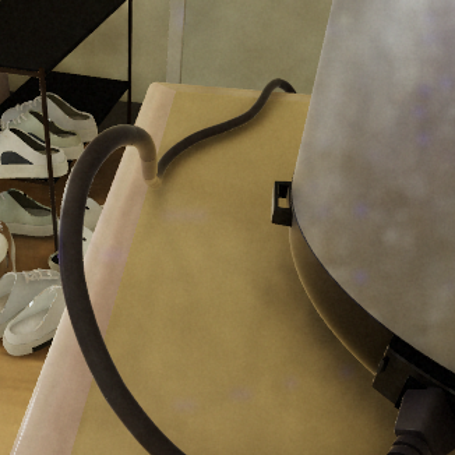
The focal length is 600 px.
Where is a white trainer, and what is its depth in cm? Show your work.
Location: (31, 157)
Opposite edges: (7, 127), (7, 178)
Size in pixels = 178 - 127 = 51 px
Real size ≈ 11.9 cm
Distance from the camera = focal length · real size / size in pixels = 600 · 11.9 / 51 = 140.0 cm
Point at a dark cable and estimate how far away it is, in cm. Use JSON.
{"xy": [151, 438], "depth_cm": 17.7}
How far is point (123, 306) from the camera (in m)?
0.297
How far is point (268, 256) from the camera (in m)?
0.330
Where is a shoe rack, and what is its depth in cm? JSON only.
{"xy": [46, 25], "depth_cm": 147.3}
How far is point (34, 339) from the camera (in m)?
1.287
